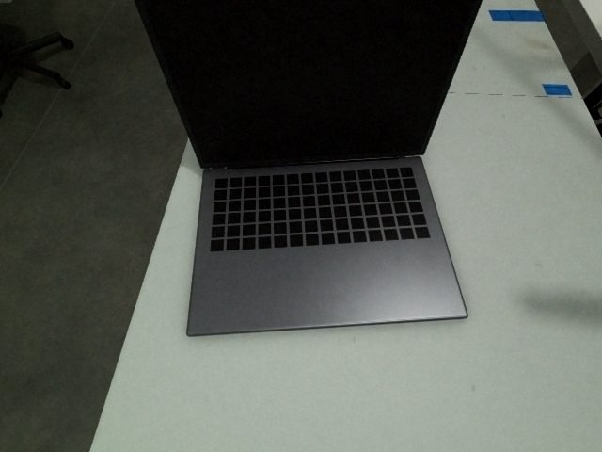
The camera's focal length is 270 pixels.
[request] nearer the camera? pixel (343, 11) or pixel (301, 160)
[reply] Pixel (343, 11).
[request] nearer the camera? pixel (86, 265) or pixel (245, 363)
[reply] Pixel (245, 363).
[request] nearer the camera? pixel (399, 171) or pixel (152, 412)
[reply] Pixel (152, 412).
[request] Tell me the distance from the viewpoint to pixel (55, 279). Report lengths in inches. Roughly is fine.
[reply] Approx. 43 inches.
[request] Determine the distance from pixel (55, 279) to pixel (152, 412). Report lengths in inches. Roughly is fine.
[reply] Approx. 46 inches.
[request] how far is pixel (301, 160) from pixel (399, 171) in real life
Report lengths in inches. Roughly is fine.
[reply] Approx. 5 inches.
